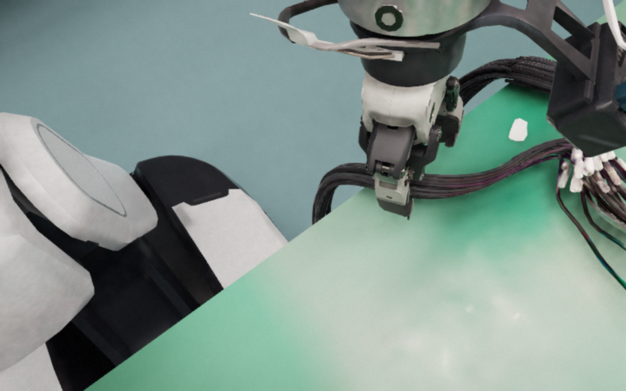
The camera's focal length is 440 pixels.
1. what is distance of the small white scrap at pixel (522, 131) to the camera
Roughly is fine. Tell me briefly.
Its depth is about 38 cm.
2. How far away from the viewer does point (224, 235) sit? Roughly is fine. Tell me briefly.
It's 86 cm away.
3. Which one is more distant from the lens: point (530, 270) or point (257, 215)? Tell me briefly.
Looks like point (257, 215).
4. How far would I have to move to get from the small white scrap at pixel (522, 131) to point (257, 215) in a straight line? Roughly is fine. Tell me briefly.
roughly 60 cm
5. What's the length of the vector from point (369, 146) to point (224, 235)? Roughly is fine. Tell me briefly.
About 65 cm, straight-line.
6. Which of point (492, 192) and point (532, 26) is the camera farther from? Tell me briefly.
Point (492, 192).
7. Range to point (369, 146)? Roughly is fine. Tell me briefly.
I'd estimate 26 cm.
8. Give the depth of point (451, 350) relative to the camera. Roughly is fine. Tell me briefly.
It's 30 cm away.
